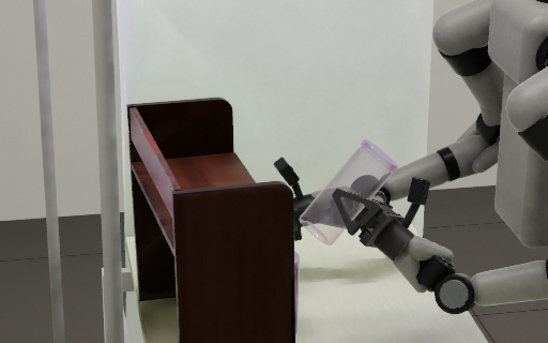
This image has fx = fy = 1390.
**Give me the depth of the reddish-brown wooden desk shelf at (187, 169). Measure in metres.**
2.42 m.

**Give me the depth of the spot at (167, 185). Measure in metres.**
2.13 m.

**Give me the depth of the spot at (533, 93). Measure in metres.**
2.09 m.

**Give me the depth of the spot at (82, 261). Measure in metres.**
4.36 m.

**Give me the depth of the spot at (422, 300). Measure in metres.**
2.57 m.

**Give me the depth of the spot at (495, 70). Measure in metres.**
2.49 m.

